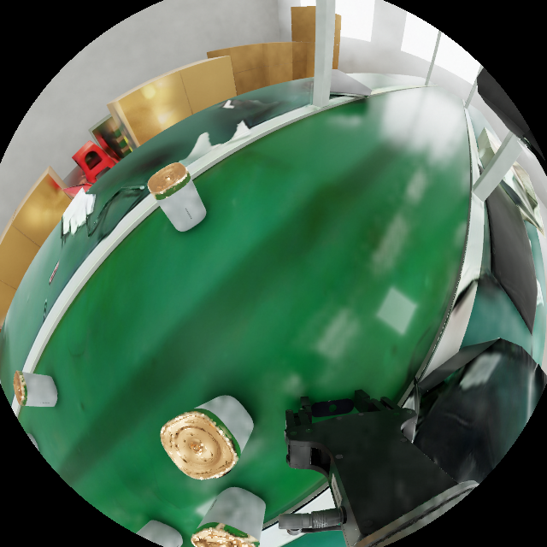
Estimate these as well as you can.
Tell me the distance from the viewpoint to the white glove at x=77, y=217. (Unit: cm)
28.0 centimeters

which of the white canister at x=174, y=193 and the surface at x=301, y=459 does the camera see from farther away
the white canister at x=174, y=193

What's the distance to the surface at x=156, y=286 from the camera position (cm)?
21.7 centimeters

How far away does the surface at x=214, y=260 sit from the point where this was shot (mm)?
227 millimeters

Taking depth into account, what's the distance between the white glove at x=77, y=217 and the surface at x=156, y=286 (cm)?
32.0 centimeters

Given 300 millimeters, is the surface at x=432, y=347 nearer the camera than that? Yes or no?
yes

